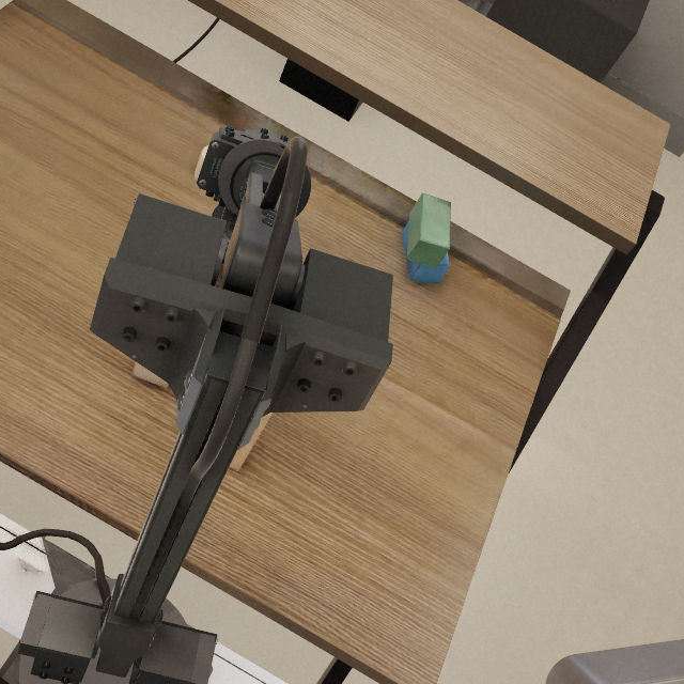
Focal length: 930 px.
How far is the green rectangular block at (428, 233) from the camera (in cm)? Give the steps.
Real size: about 6.8 cm
Edges: (427, 265), (431, 195)
Apparent size = sqrt((431 - 427)^2 + (265 - 195)^2) = 70 px
Depth = focal length * real size / apparent size = 930 * 6.8 / 70 = 90.3 cm
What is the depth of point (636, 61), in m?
2.345
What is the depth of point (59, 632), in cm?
48.9
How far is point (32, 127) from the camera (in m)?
0.844
